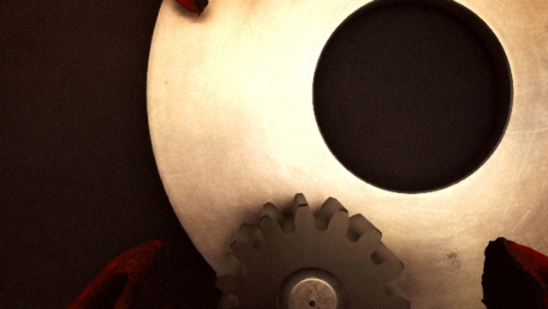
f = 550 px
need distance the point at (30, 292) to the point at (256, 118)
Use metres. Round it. 0.08 m
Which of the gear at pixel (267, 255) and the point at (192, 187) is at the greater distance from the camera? the point at (192, 187)
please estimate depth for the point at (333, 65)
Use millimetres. 148 mm
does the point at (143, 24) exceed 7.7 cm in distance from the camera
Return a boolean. true
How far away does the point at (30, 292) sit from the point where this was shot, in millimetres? 151 mm
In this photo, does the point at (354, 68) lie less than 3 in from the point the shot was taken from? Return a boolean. false
